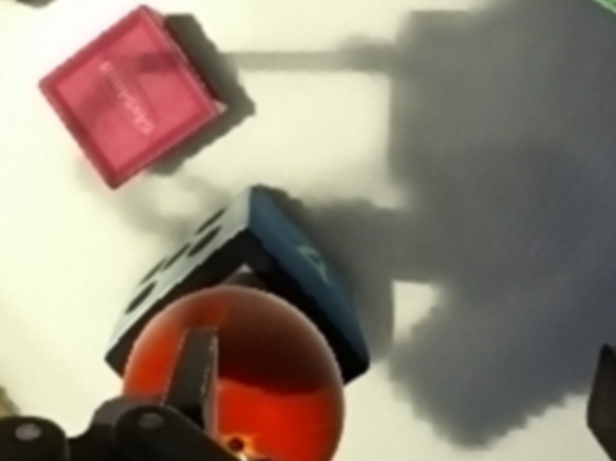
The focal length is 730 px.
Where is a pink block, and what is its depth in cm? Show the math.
Location: (140, 106)
Opposite edges: (92, 39), (170, 149)
Size in pixels = √((170 − 92)² + (149 − 39)²) = 135 px
Physical size ≈ 5.4 cm
Distance from the camera = focal length × physical size / size in pixels = 730 × 5.4 / 135 = 29.2 cm
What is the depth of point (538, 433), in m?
0.377
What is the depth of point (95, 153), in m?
0.285
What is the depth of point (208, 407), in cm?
12.2
